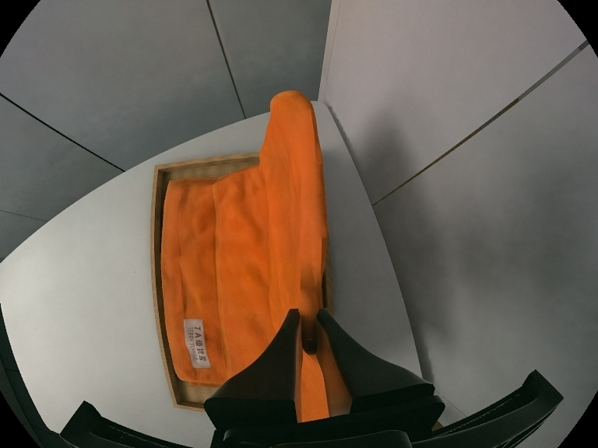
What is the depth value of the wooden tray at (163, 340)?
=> Somewhere near 0.293 metres.
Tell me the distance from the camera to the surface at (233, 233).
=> Around 0.313 metres.
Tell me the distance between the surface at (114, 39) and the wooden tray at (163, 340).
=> Around 0.468 metres, point to point.
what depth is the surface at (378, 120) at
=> It's about 0.262 metres away.
